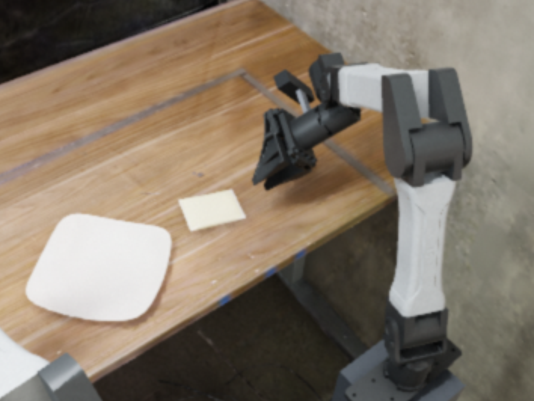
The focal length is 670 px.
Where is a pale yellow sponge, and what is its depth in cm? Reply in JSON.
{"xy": [228, 207], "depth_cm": 122.8}
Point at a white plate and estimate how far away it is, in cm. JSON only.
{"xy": [124, 276], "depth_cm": 112.4}
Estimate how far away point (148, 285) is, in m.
1.105
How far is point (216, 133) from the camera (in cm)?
137.6
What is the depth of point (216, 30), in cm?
161.1
